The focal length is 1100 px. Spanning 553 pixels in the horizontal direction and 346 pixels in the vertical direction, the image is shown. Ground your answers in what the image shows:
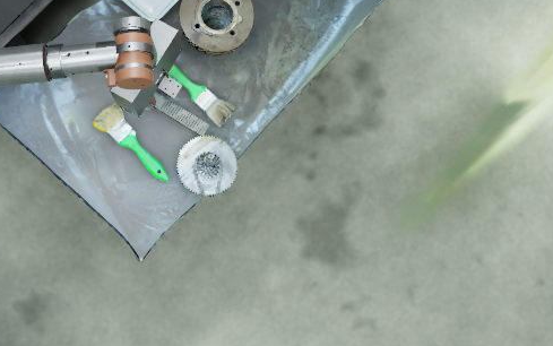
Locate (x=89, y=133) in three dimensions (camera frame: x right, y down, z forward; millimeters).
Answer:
(-336, -70, 1970)

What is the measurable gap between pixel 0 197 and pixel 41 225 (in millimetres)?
119

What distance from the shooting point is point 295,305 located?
2.669 m

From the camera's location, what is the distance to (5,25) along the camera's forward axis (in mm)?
2298

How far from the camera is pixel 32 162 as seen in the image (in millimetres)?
2645

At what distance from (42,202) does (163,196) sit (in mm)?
756

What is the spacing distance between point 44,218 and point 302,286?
643 millimetres

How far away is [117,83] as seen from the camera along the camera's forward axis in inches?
63.51

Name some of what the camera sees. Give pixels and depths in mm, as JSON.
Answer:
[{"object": "brown metal cylinder", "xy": [239, 23], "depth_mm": 1921}, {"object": "green paintbrush", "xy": [213, 111], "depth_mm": 1993}]

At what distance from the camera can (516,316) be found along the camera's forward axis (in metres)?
2.733

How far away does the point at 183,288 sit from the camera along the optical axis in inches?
104.02

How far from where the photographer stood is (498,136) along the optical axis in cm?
280.2

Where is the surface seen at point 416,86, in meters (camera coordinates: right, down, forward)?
(0.355, -0.219, 2.796)

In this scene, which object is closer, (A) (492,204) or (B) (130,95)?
(B) (130,95)

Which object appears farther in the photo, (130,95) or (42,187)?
(42,187)

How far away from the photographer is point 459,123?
2.794 m

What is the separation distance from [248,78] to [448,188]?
0.908 metres
